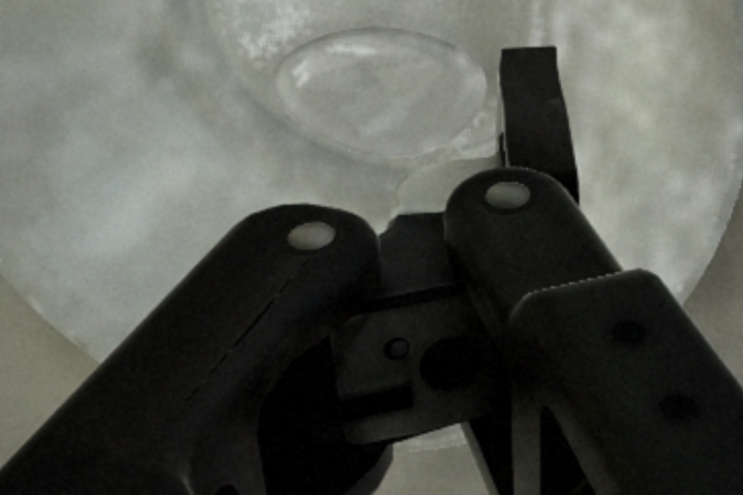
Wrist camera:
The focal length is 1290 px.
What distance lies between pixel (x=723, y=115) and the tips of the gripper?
approximately 16 millimeters

